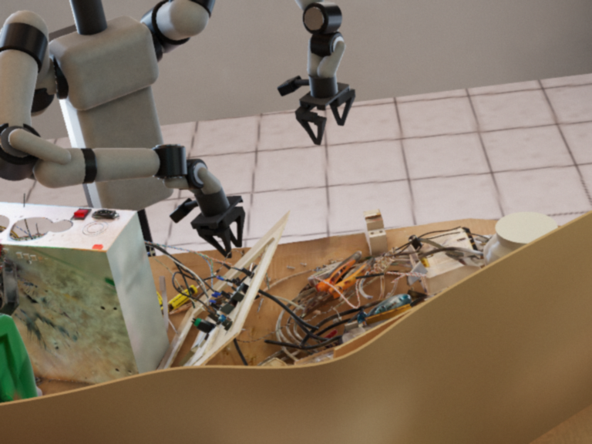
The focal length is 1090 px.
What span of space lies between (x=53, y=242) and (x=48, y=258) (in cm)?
2.9

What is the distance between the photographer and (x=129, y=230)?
186.8cm

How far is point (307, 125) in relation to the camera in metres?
2.29

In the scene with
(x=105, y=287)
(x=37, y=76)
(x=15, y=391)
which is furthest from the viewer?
(x=37, y=76)

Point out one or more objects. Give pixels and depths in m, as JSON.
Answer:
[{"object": "cream framed panel", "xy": [230, 314], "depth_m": 1.892}]

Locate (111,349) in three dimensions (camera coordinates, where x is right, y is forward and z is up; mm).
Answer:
(-326, 1922, -225)

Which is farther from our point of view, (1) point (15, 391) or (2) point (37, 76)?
(2) point (37, 76)

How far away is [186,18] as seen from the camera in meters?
2.12

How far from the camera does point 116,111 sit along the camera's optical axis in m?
2.22

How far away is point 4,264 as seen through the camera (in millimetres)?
1857

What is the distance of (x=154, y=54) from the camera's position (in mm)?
2191

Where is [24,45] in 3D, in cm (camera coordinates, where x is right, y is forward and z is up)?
(-49.3, 197.7, 32.1)

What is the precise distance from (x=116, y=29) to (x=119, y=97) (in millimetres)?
142

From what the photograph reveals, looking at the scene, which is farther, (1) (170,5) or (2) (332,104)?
(2) (332,104)

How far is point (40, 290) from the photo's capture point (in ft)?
6.21

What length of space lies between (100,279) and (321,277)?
1.513ft

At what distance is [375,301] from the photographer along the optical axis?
2.02 metres

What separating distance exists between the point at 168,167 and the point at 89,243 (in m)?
0.25
